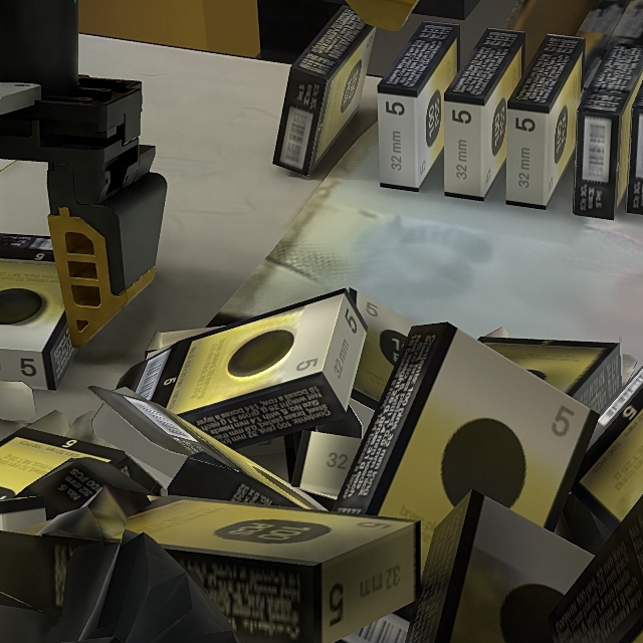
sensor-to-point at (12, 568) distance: 0.384m
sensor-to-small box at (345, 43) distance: 0.775m
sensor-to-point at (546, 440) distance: 0.439m
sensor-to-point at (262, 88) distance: 0.857m
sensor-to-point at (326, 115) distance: 0.768m
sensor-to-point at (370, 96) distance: 0.844m
